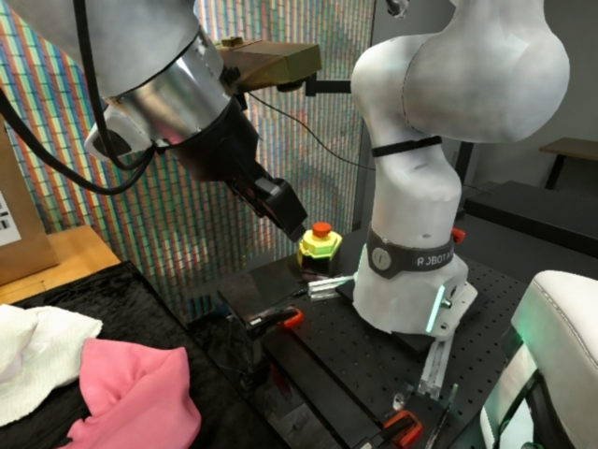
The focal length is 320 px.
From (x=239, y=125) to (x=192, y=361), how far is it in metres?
0.36

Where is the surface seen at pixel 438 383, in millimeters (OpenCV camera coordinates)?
(176, 199, 399)

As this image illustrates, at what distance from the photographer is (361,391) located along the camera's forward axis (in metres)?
0.41

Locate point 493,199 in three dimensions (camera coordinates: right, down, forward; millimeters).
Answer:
(592, -75, 963)

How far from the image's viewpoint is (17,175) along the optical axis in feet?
1.89

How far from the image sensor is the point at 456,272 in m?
0.48

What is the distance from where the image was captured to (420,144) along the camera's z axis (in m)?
0.41

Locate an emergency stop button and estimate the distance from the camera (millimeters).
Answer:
[316, 261], 619 millimeters

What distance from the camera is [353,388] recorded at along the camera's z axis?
418mm

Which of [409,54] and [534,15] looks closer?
[534,15]

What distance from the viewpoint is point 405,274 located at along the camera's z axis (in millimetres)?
436

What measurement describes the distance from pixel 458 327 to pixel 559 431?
11.24 inches

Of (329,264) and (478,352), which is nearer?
(478,352)

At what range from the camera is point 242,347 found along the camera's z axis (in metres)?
1.58

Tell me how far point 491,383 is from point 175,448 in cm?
40.1

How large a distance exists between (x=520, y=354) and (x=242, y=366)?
1.40 meters

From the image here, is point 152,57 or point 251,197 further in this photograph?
point 251,197

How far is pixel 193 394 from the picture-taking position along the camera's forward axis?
1.363 ft
